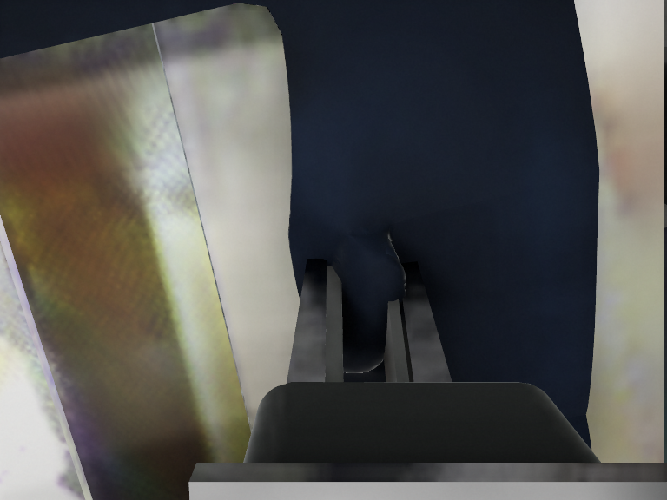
Q: Does the gap between the lens and the point at (x=230, y=456) exceed 0.12 meters?
A: yes
Q: Now find how far the point at (x=152, y=363) is from the point at (x=97, y=215). No need to be exact. Use a full sentence.
A: Measured in 3D, the distance from the point at (x=97, y=215) to the point at (x=152, y=363) is 0.05 meters.
Q: Measured from the camera, is the point at (x=152, y=363) farther than the point at (x=378, y=235)?
A: yes
Q: I need to know which of the point at (x=97, y=215) and the point at (x=381, y=214) is farther from the camera. Use a full sentence.
A: Of the point at (x=97, y=215) and the point at (x=381, y=214), the one farther from the camera is the point at (x=97, y=215).
